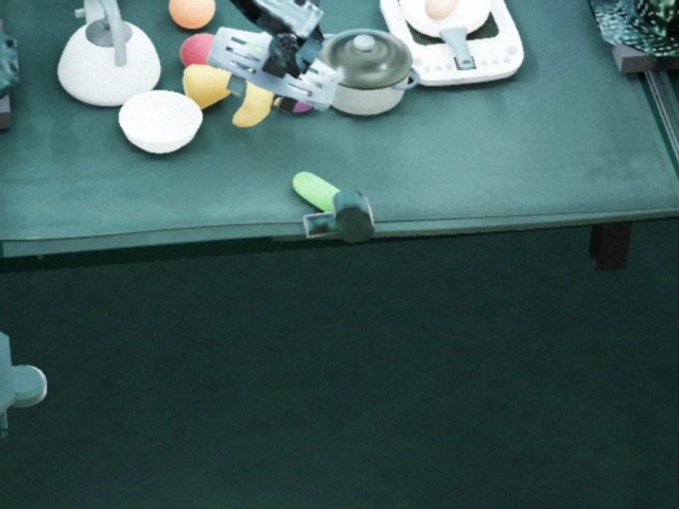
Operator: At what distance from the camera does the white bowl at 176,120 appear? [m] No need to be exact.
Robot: ~3.3 meters
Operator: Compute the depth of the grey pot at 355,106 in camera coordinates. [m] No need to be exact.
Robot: ~3.3 meters
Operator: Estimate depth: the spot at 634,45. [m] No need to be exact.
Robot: ~3.4 meters
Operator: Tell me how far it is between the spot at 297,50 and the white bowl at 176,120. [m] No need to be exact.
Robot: ~0.3 meters
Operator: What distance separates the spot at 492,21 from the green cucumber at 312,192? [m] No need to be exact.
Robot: ~0.4 meters
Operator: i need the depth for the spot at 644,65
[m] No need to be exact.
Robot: ~3.4 meters
